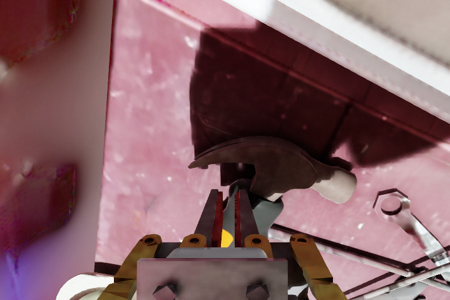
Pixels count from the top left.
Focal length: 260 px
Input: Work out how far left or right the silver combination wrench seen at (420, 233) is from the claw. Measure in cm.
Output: 14.4 cm to the right, roughly.
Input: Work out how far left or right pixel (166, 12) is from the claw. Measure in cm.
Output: 3.9 cm to the left, roughly.
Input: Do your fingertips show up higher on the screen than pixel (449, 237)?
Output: Yes.
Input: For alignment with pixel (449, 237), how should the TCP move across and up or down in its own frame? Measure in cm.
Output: You'd move 16.7 cm to the right and 3.2 cm down.
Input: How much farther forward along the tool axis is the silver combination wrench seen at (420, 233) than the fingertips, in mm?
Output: I'd say 9 mm.
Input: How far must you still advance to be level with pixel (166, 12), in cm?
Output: Looks like 3.7 cm.
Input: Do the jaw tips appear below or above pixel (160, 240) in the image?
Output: In the image, the jaw tips are above pixel (160, 240).
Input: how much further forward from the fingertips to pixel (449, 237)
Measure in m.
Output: 0.010 m from the fingertips.
